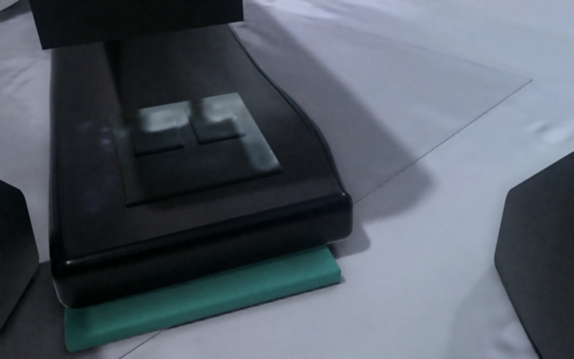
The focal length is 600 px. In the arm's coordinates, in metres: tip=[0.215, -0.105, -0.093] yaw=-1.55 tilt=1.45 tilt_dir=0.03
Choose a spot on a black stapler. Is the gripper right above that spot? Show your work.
Black stapler: pixel (176, 166)
Spot straight below the gripper: (267, 248)
Offset right in the image ~ -0.013 m
Offset up in the image ~ 0.008 m
Image right, in the arm's axes = (cos(yaw), sin(yaw)) = (cos(-1.55), sin(-1.55)) = (0.021, -1.000)
Image up, in the arm's axes = (-sin(yaw), cos(yaw)) = (1.000, 0.021)
Move = offset right * image right + offset up * image up = -0.013 * (0.021, -1.000) + 0.008 * (1.000, 0.021) = (0.008, 0.013) m
Target = tip + move = (0.215, -0.105) + (0.008, 0.013) = (0.223, -0.092) m
Length of the move = sqrt(0.008**2 + 0.013**2) = 0.015 m
Lined up (within 0.02 m)? 0.015 < 0.02, so yes
